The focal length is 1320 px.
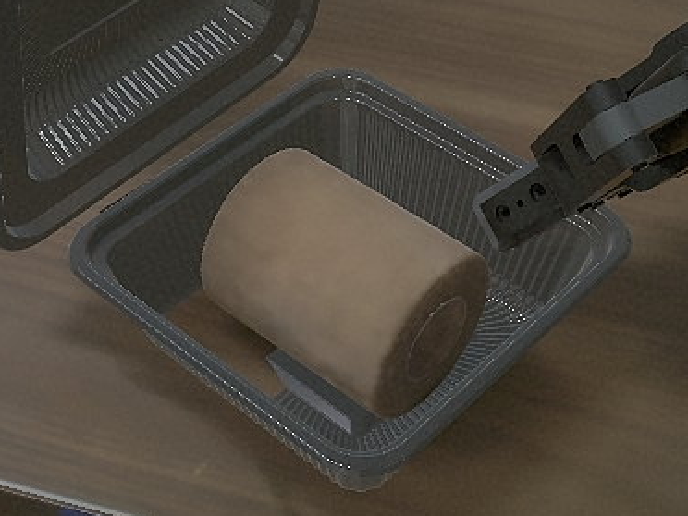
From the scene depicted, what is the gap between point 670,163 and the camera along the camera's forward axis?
1.294ft

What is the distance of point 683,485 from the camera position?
1.400ft

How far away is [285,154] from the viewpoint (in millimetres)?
430

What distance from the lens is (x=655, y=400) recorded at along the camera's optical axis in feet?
1.470

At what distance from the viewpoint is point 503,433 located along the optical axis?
17.14 inches

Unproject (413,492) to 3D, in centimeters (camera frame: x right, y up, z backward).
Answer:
(2.2, -7.5, -41.9)

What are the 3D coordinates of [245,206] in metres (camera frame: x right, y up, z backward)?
(-0.031, 0.016, -0.418)

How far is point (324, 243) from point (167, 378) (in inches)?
3.11

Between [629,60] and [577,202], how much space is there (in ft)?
0.626

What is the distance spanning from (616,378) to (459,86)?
0.153m

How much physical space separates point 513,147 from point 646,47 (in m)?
0.091

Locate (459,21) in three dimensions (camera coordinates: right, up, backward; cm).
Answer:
(5.0, 10.3, -57.2)

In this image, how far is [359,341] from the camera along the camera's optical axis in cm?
39.5

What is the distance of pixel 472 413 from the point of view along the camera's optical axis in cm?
44.0

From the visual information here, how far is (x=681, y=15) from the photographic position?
58.4 centimetres

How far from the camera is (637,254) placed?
19.33 inches
